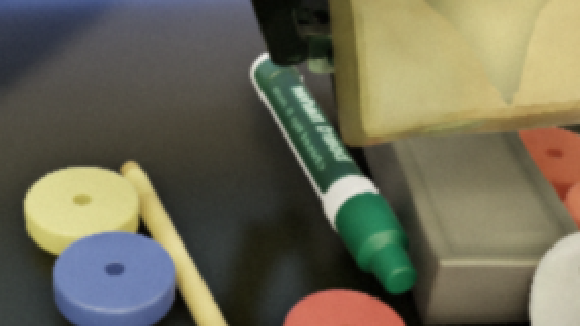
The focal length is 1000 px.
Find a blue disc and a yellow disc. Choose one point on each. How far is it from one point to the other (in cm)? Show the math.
Blue disc: pixel (108, 267), depth ≈ 30.4 cm
Yellow disc: pixel (86, 192), depth ≈ 32.8 cm
Difference in the image plane ≈ 2.7 cm
Depth difference = 32.8 - 30.4 = 2.4 cm
Total distance = sqrt(difference in the image plane^2 + depth difference^2) = sqrt(2.7^2 + 2.4^2) = 3.6 cm
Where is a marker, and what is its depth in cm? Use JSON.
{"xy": [287, 109], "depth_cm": 36.6}
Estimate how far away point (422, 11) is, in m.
0.20
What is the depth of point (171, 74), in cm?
40.8
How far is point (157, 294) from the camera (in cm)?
29.5
